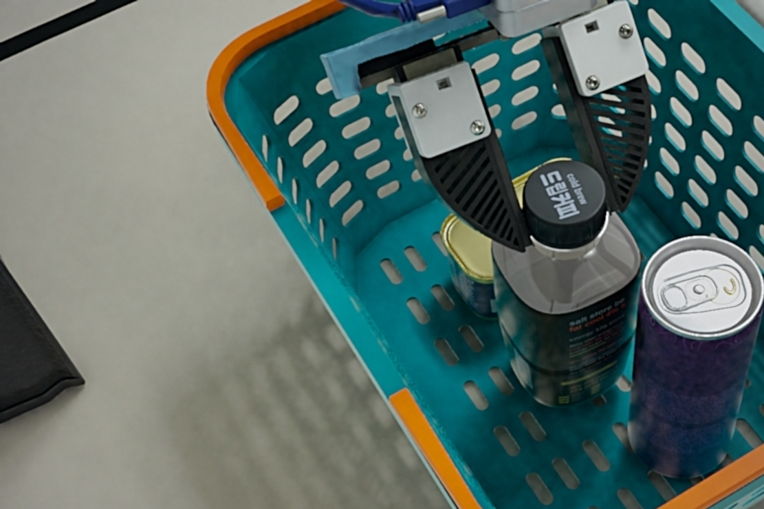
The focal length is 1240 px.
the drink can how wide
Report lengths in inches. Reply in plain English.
About 2.2 in.
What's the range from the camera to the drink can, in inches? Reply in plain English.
Roughly 22.1 in from the viewpoint.
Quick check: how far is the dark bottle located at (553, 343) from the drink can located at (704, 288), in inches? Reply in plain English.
roughly 3.4 in
